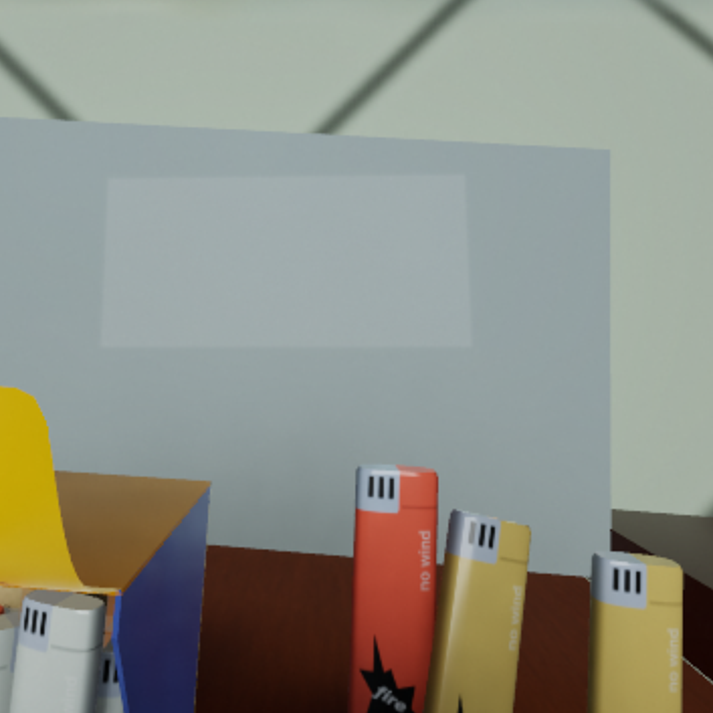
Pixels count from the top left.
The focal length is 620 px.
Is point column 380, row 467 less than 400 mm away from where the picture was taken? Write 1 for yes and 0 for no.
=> 1
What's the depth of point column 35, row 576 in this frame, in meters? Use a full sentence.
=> The camera is separated from point column 35, row 576 by 0.088 m.
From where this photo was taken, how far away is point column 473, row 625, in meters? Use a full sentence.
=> From where the picture was taken, point column 473, row 625 is about 0.192 m away.
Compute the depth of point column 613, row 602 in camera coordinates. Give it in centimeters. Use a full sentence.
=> In this image, the depth of point column 613, row 602 is roughly 20.0 cm.
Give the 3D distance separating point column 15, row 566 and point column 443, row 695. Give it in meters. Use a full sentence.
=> The segment joining point column 15, row 566 and point column 443, row 695 has a length of 0.138 m.
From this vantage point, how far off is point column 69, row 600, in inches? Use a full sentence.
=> Point column 69, row 600 is at a depth of 7.1 in.
